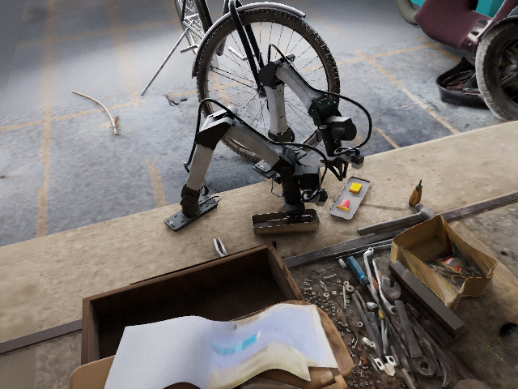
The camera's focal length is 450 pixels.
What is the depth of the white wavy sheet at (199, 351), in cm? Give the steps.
True size ≈ 45.0 cm
Endpoints: (113, 361), (327, 338)
Size in the image = √((327 − 113)² + (361 − 338)²) = 215 px
Distance = focal length × true size / size in the image = 450 × 45.0 / 215 = 94.2 cm
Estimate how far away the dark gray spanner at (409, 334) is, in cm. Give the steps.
True size ≈ 30.7 cm
Endpoints: (384, 275), (428, 377)
Size in the image = √((428 − 384)² + (377 − 275)²) = 111 px
Distance = focal length × true size / size in the image = 450 × 30.7 / 111 = 124.5 cm
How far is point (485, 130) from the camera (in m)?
1.95
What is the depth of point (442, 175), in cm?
172.5
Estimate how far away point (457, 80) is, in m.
2.52
